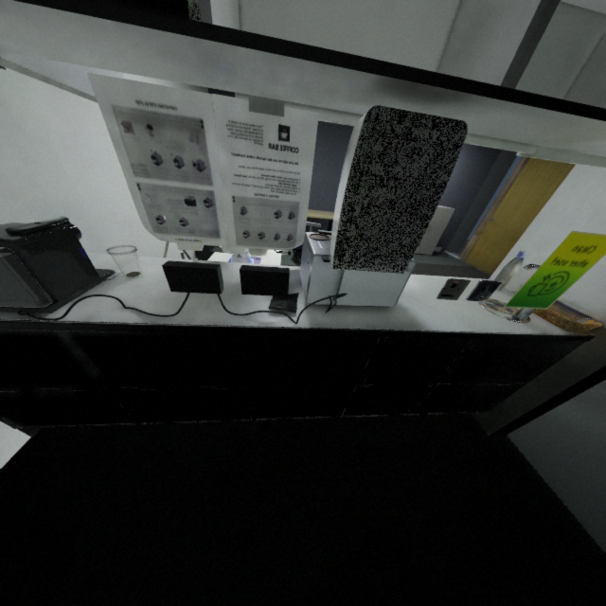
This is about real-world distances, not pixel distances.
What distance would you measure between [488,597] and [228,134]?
1.911 meters

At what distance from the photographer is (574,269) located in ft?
2.172

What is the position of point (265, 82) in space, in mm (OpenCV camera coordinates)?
(-90, -532, 449)

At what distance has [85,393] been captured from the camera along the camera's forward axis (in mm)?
862

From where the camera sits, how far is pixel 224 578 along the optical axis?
76.5 centimetres

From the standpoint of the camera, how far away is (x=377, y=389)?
3.416 feet

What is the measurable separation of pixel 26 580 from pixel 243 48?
1840 mm

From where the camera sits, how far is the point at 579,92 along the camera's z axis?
565 mm

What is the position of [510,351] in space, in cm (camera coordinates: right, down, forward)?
(103.6, 24.3, 92.6)

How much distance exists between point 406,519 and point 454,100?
5.464 feet

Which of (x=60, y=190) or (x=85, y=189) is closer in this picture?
(x=60, y=190)

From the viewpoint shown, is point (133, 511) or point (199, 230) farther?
point (133, 511)

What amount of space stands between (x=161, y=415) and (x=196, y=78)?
55.42 inches

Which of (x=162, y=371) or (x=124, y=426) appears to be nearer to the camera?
(x=162, y=371)

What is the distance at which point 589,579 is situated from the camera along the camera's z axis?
2.819 feet

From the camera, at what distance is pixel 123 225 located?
63.06 inches

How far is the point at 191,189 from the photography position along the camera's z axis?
17.40 inches
